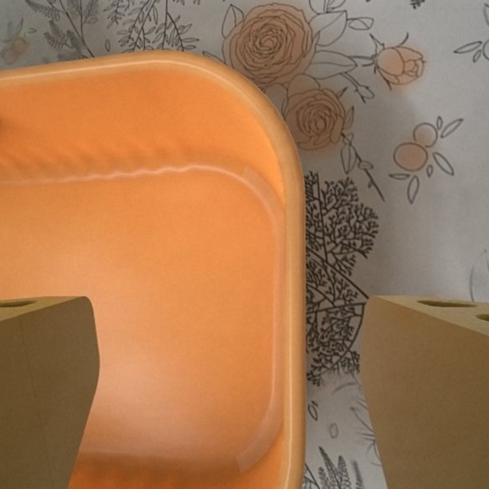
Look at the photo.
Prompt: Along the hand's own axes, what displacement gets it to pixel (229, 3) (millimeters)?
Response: 4 millimeters to the left, then 67 millimeters up, then 179 millimeters forward

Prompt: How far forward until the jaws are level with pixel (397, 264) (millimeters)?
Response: Approx. 104 millimeters

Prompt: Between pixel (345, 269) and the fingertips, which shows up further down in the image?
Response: The fingertips

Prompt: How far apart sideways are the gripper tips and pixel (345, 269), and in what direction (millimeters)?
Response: 44 millimeters to the right

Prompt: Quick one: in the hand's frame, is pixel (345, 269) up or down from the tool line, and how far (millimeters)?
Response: 38 millimeters down

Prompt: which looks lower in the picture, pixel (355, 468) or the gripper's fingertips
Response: Pixel (355, 468)

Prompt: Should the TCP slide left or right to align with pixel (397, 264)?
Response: Right

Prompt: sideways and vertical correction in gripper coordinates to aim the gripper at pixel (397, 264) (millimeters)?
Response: 64 millimeters to the right, then 34 millimeters down

